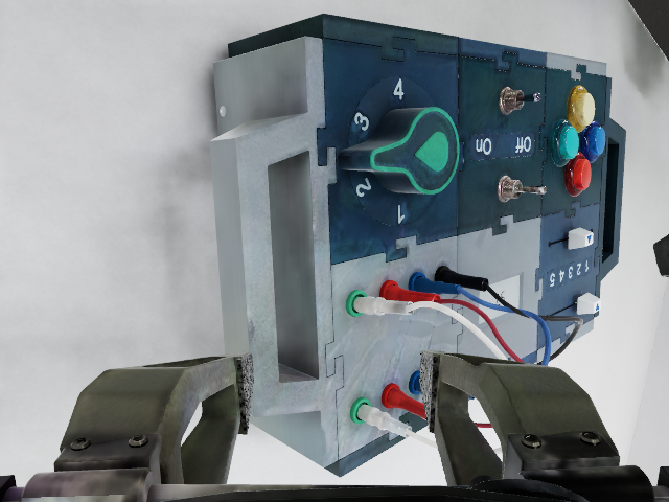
Q: Is pixel (324, 118) more in the foreground than pixel (666, 247)?
A: Yes B: No
A: B
Q: Is pixel (269, 277) more in the foreground than pixel (264, 9)?
A: No B: Yes
A: B
Q: What's the as-the-crow-flies distance from pixel (269, 277) to pixel (33, 163)?
A: 11.4 cm B: 6.5 cm
A: A
Q: Find the depth of pixel (33, 273).
A: 5.6 cm B: 14.8 cm C: 24.2 cm D: 9.1 cm
A: C
Q: I want to know how far pixel (33, 163) is from the camera.
A: 78.1 cm B: 13.1 cm C: 23.8 cm D: 43.1 cm
A: C
